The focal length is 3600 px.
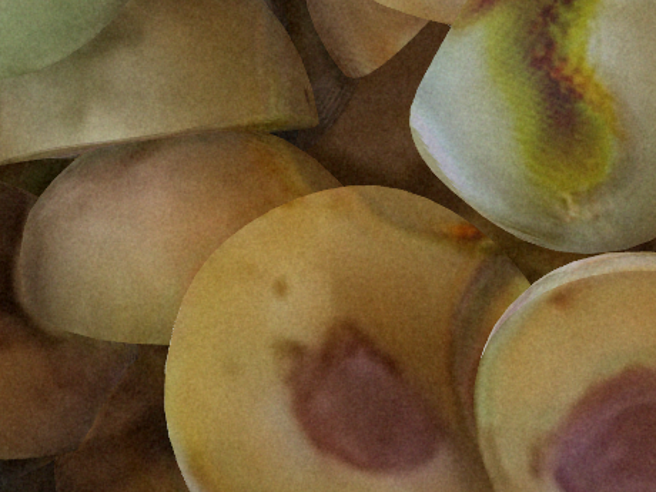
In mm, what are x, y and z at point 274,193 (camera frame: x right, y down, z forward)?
(-10, -10, 673)

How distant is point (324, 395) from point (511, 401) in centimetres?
3.5

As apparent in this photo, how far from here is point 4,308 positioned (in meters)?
0.675

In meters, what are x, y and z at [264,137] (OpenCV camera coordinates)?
(-0.012, -0.021, 0.687)

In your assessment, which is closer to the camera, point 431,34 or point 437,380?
point 437,380

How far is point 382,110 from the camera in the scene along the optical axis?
0.716 metres

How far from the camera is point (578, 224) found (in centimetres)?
62.4

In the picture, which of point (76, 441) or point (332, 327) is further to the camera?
point (76, 441)

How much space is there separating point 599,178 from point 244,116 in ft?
0.268

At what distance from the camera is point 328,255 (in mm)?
640

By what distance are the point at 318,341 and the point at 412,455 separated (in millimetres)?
27

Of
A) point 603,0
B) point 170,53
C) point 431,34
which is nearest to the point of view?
point 603,0

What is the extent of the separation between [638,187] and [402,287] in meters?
0.050

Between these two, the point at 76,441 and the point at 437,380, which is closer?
the point at 437,380

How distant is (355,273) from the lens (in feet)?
2.100

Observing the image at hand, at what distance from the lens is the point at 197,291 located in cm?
63.6

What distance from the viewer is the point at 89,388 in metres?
0.684

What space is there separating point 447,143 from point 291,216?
0.104 feet

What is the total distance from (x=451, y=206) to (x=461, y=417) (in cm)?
7.1

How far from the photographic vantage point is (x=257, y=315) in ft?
2.090

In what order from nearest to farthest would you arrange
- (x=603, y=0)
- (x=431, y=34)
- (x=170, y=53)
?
(x=603, y=0) < (x=170, y=53) < (x=431, y=34)

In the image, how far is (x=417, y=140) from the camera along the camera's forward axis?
641mm

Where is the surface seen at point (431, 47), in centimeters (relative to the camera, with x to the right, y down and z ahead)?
(2.1, -3.9, 71.8)
